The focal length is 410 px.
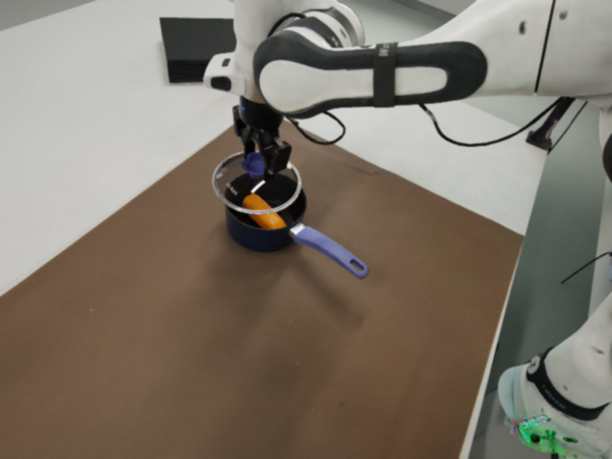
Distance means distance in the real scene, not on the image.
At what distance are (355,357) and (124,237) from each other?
0.514 m

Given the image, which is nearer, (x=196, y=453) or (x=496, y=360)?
(x=196, y=453)

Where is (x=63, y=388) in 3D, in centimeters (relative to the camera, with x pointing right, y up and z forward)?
(-37.9, -24.8, 63.3)

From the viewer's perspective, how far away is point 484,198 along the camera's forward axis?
42.33 inches

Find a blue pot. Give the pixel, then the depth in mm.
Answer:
(306, 236), 796 mm

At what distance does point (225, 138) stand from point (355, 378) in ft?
2.250

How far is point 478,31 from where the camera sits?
396 millimetres

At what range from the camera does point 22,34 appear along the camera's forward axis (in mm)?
1247

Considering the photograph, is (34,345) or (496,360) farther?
(496,360)

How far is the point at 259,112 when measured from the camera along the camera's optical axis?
628 millimetres

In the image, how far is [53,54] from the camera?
3.948 ft

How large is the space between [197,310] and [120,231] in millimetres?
247

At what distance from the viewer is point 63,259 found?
0.776m

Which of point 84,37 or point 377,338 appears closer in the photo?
point 377,338

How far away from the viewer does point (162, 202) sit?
900 millimetres

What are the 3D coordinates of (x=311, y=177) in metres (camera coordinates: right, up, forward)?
(0.013, 0.131, 1.022)

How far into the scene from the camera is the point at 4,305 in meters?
0.702

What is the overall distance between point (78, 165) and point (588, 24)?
966mm
